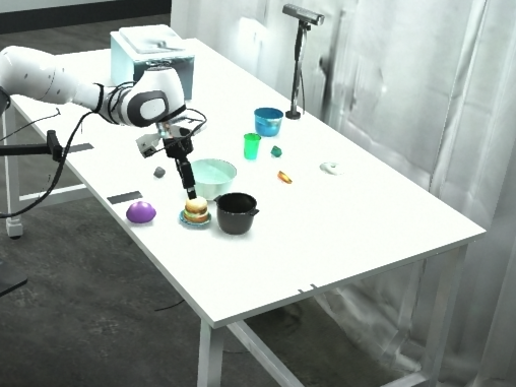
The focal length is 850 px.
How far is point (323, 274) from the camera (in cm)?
229.7
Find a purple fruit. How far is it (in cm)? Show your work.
Location: (141, 207)
Endpoints: (126, 212), (156, 212)
Size in the image = 156 - 126 = 30 px
Actual size ≈ 8.5 cm
Depth = focal length × actual size / size in the image = 850 × 8.5 / 30 = 240.8 cm
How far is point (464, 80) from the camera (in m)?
2.79
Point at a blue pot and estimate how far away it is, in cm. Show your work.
Location: (262, 118)
Endpoints: (254, 121), (282, 121)
Size in the image = 282 - 254 = 28 px
Actual size ≈ 10.0 cm
Depth = focal length × actual size / size in the image = 850 × 10.0 / 28 = 303.6 cm
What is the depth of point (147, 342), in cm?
317.4
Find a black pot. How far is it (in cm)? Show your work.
Location: (230, 218)
Endpoints: (216, 217), (258, 209)
Size in the image = √((258 - 216)² + (217 - 209)²) = 43 px
Actual size ≈ 12.3 cm
Depth = focal length × actual size / size in the image = 850 × 12.3 / 43 = 243.1 cm
